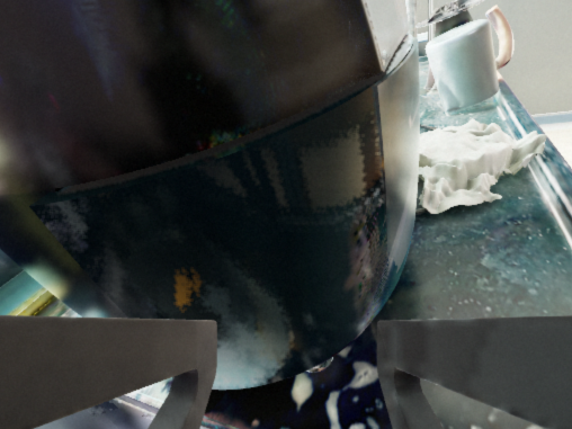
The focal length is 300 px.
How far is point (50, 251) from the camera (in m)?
0.112
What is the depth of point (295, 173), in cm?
9.3
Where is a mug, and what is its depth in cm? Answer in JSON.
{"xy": [468, 69], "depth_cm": 42.9}
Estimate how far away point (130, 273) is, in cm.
9.7
